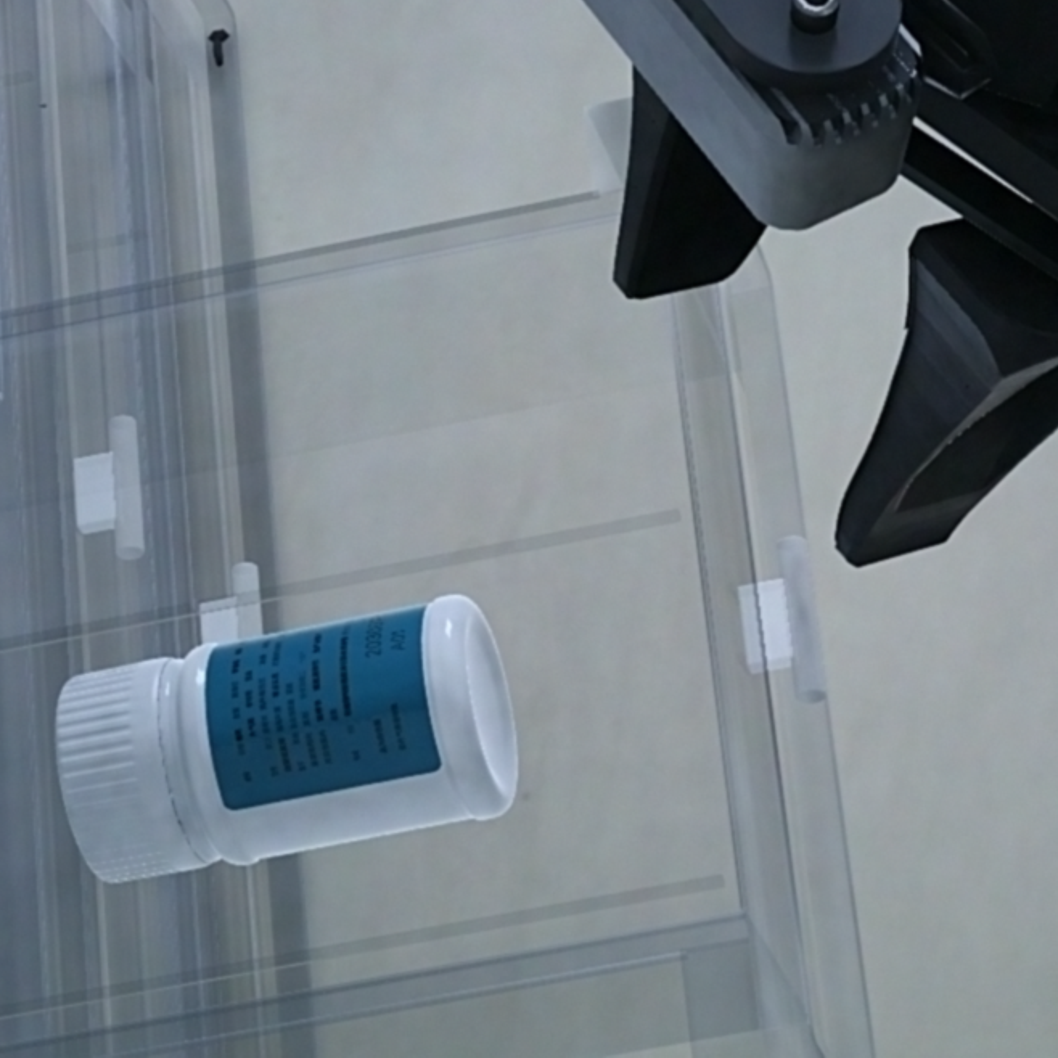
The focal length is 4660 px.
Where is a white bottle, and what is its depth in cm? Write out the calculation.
Pixel: (233, 711)
Edge pixels: (315, 625), (358, 840)
Size in the image = √((358 - 315)² + (840 - 625)²) = 219 px
Physical size ≈ 3.6 cm
Distance = focal length · physical size / size in the image = 4660 · 3.6 / 219 = 76.6 cm
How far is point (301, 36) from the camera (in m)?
1.057
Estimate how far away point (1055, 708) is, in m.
0.950
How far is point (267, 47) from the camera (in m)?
1.058
